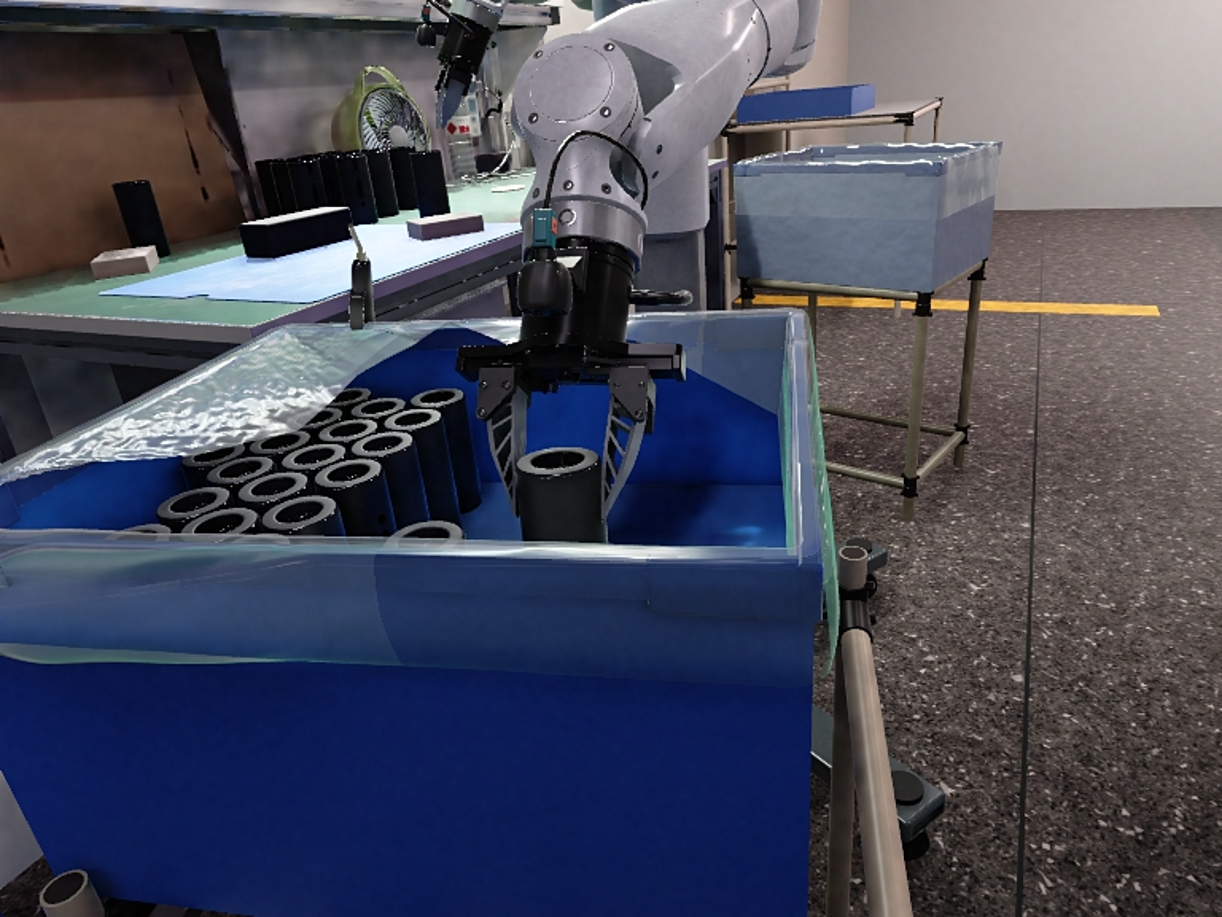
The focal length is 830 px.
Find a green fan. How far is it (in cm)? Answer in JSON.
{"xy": [379, 117], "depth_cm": 164.6}
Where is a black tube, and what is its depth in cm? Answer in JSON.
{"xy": [148, 230], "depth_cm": 125.5}
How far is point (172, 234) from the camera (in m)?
1.414
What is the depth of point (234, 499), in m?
0.631
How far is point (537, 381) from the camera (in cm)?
53.1
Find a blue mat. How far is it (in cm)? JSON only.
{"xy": [247, 280], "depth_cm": 102.4}
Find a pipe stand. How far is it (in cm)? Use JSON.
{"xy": [852, 704], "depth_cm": 71.4}
